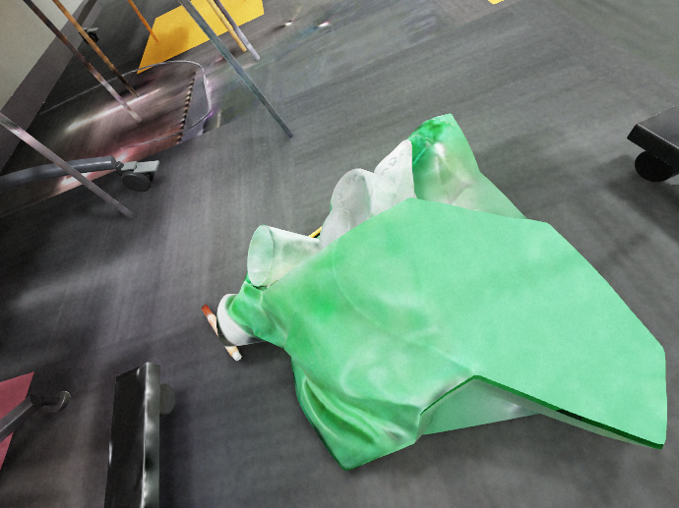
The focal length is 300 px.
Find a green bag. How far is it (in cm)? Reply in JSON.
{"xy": [367, 358], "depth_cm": 27.6}
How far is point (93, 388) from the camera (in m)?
0.551
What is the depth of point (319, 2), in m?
1.095
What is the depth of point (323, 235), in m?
0.445
